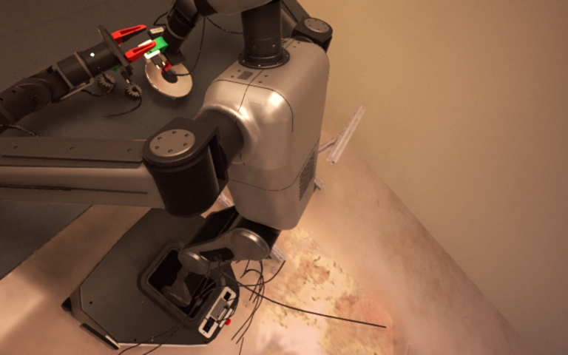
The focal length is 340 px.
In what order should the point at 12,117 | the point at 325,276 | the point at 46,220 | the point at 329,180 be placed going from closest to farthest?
the point at 12,117 → the point at 46,220 → the point at 325,276 → the point at 329,180

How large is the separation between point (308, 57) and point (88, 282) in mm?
1147

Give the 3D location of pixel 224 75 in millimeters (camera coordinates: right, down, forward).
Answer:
(-98, -169, 563)

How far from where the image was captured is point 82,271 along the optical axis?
1.53m

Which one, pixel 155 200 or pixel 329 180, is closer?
pixel 155 200

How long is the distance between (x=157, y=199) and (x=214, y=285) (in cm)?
115.9

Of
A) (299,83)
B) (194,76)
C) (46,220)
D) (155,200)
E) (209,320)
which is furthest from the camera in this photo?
(209,320)

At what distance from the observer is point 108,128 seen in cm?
89.9

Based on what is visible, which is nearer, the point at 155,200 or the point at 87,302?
the point at 155,200

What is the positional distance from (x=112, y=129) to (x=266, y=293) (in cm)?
146.9

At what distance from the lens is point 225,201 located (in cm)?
198.6

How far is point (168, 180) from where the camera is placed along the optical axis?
0.44 m

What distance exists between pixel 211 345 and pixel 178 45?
148.6 centimetres

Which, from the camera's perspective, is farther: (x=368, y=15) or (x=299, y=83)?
(x=368, y=15)

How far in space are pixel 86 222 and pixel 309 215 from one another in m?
1.45

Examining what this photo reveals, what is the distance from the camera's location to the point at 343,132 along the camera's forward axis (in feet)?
5.75

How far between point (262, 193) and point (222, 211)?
462 millimetres

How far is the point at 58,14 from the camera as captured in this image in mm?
933

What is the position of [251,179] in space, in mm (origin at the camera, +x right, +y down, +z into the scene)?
(-62, 3, 638)

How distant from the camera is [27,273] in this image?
4.648ft

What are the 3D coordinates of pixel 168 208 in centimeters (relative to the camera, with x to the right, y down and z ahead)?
(-16.4, 4.3, 48.3)

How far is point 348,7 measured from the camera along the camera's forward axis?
2476 millimetres

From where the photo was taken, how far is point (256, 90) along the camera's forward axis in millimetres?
529
